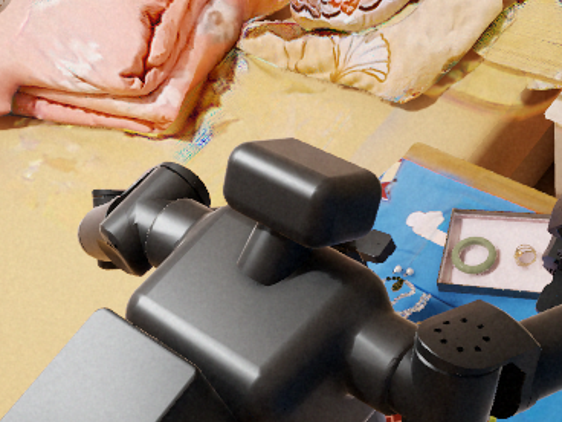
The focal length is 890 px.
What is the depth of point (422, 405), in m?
0.89
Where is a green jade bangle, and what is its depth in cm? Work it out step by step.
Pixel: (455, 251)
Edges: (452, 255), (495, 255)
Size in pixels = 495 - 452 = 43 px
Physical size ≈ 8.0 cm
Distance = focal length * physical size / size in pixels = 890 * 8.0 / 43 = 165.6 cm
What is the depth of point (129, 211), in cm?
112.6
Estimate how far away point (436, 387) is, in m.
0.86
